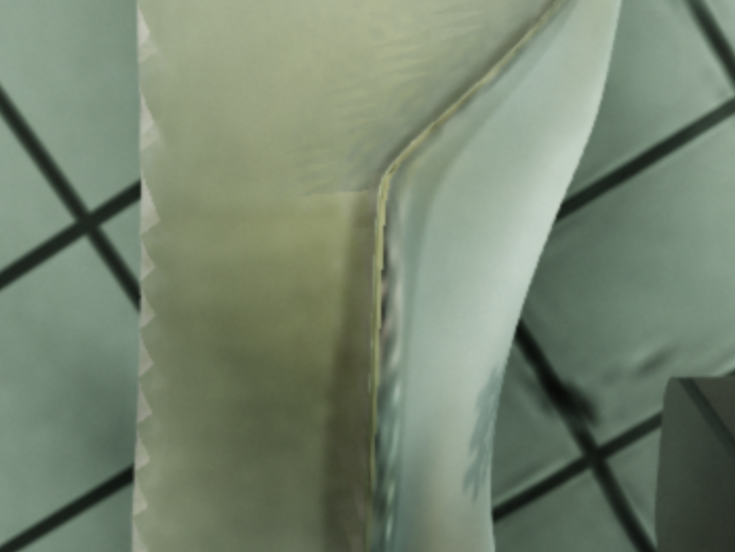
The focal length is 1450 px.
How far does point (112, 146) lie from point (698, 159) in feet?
0.283

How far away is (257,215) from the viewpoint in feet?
0.398

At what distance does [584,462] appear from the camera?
0.228 meters

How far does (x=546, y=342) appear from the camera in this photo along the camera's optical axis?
0.729ft

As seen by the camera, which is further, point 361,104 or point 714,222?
point 714,222

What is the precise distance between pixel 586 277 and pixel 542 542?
0.145 feet

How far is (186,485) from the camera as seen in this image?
13.1 cm

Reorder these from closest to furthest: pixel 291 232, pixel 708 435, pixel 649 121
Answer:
pixel 291 232
pixel 708 435
pixel 649 121

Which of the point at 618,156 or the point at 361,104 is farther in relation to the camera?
the point at 618,156

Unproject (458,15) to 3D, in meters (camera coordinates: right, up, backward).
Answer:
(0.007, 0.022, -0.120)

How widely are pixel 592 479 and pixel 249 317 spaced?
118mm

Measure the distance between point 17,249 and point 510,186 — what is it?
0.361 feet

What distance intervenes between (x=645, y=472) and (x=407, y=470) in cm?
10.9

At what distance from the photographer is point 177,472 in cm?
13.1

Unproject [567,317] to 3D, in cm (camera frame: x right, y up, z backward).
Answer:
(3.0, -0.6, -22.1)

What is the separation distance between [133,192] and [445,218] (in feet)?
0.336

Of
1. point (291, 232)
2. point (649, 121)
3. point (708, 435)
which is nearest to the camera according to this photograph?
point (291, 232)

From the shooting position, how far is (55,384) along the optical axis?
0.734 ft

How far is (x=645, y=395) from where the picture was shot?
224 millimetres

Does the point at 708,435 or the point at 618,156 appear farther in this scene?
the point at 618,156

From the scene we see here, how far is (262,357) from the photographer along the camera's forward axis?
0.406 feet

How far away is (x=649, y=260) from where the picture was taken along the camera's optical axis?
0.219 m

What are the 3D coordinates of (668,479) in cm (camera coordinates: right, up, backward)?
(3.3, -2.2, -16.0)
